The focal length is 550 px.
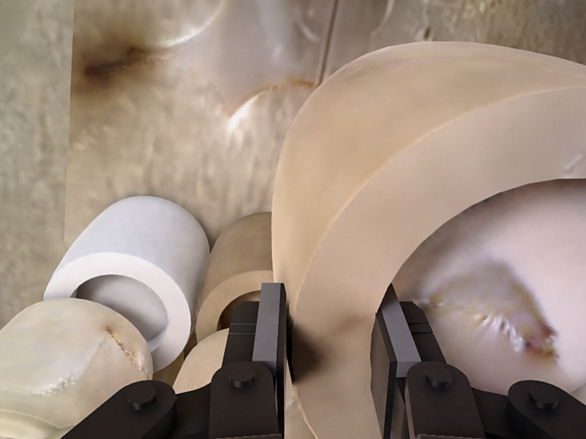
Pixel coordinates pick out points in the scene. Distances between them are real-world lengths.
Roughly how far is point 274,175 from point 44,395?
0.977 ft

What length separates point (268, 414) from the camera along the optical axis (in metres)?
0.098

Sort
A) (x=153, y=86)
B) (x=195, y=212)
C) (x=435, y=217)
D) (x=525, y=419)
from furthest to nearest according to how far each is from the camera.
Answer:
1. (x=195, y=212)
2. (x=153, y=86)
3. (x=435, y=217)
4. (x=525, y=419)

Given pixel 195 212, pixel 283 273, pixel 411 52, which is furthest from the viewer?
pixel 195 212

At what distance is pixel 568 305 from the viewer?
0.517 ft

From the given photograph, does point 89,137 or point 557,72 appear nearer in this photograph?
point 557,72

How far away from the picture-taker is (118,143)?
1.775 feet

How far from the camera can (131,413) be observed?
0.322 ft

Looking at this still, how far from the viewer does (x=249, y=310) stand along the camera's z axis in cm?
14.0

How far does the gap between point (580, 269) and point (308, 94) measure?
1.323 feet

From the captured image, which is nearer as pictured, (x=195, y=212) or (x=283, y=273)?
(x=283, y=273)

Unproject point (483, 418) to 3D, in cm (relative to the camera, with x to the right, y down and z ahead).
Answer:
(3.6, 3.8, 10.4)

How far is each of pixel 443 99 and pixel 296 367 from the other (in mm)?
73

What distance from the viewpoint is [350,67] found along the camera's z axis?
21.6cm

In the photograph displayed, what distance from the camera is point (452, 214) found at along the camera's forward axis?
124 millimetres

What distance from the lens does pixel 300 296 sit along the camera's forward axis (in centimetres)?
12.9

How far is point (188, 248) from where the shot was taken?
0.503 metres

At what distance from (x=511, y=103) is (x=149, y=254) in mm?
377

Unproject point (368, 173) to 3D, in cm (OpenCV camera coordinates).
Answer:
(1.6, -1.0, 12.1)

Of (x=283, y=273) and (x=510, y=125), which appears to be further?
(x=283, y=273)

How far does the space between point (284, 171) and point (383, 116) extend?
5.8 cm

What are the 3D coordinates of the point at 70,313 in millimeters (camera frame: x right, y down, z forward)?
(-173, 73, 427)

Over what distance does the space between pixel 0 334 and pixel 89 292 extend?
81 mm
